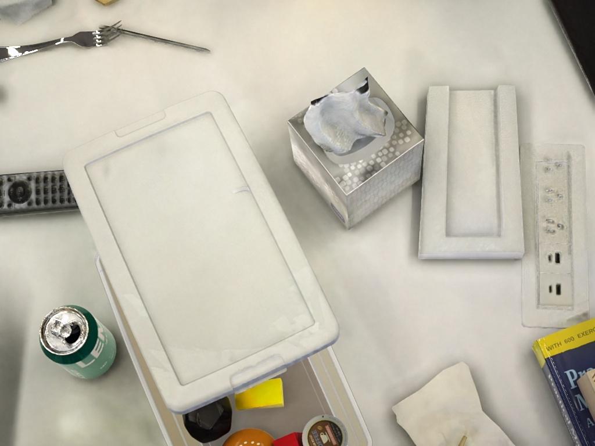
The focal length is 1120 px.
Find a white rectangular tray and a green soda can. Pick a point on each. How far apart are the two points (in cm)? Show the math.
White rectangular tray: at (473, 188), depth ≈ 135.3 cm
Green soda can: at (95, 351), depth ≈ 123.8 cm
Gap in the image plane ≈ 47.2 cm
Depth gap = 135.3 - 123.8 = 11.5 cm
Total distance = √(gap in the image plane² + depth gap²) = √(47.2² + 11.5²) = 48.6 cm
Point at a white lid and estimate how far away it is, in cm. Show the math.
Position in the image: (228, 291)
Edges: (139, 120), (260, 383)
Size in pixels = √((260 - 139)² + (383 - 120)²) = 289 px
Real size ≈ 33.7 cm
Depth = focal length · real size / size in pixels = 1120 · 33.7 / 289 = 130.6 cm
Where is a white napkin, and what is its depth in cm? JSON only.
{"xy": [454, 392], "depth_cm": 126.6}
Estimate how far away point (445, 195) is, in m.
1.34
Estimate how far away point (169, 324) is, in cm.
120.6
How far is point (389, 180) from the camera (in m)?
1.29
